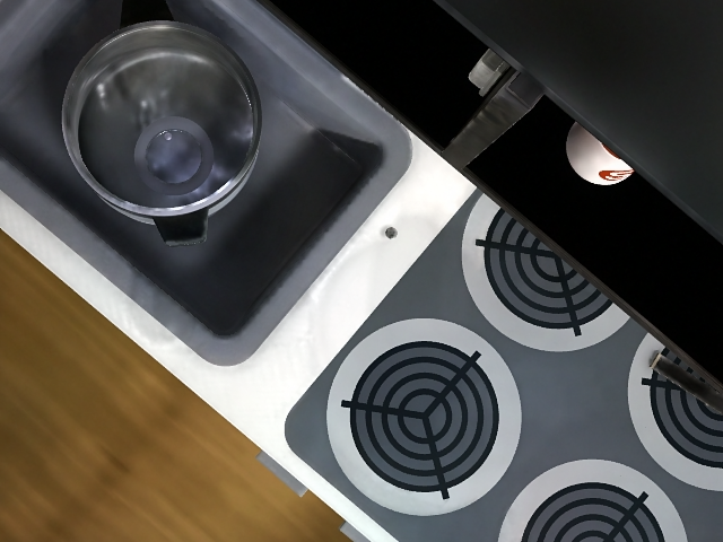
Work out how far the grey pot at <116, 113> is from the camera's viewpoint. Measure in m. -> 0.861 meters
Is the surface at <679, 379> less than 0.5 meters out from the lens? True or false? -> false
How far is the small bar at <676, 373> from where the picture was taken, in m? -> 0.803 meters
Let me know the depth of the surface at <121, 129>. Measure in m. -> 0.860 meters
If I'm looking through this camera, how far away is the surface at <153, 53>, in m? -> 0.865 meters
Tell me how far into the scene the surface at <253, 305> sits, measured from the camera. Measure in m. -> 0.826 meters
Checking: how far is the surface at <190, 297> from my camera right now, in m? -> 0.855 meters
